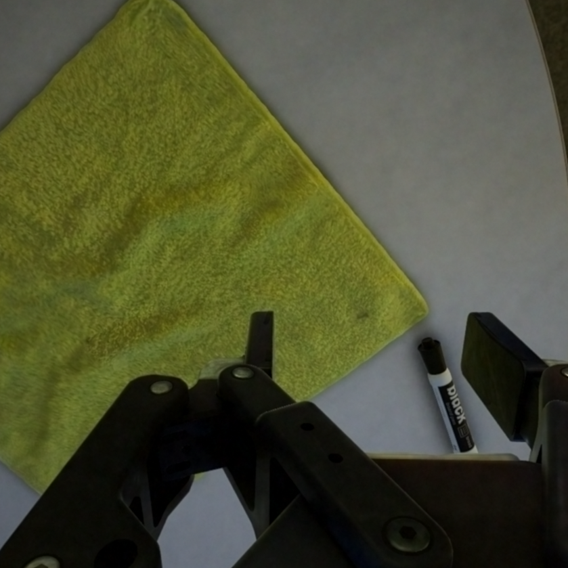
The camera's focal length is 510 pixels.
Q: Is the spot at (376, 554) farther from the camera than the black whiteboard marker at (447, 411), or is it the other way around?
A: The black whiteboard marker at (447, 411).
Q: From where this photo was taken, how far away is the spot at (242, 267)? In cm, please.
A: 38.7 centimetres.
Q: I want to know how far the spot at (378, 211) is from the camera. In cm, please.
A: 38.7 centimetres.
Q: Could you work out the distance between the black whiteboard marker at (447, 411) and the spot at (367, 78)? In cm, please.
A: 26.3 centimetres.
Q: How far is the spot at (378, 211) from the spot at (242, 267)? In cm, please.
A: 11.1 centimetres.
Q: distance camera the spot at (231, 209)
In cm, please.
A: 37.4 centimetres.
